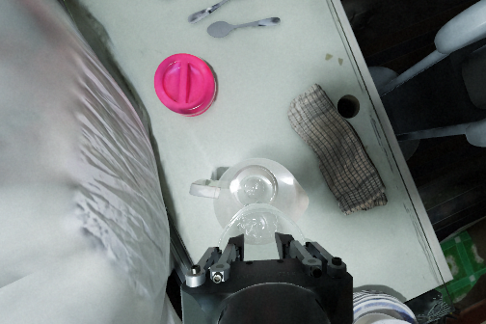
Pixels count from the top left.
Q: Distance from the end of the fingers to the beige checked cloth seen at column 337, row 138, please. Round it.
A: About 41 cm.
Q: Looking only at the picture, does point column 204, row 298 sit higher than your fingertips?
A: No.
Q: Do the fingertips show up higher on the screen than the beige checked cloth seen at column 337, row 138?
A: No.
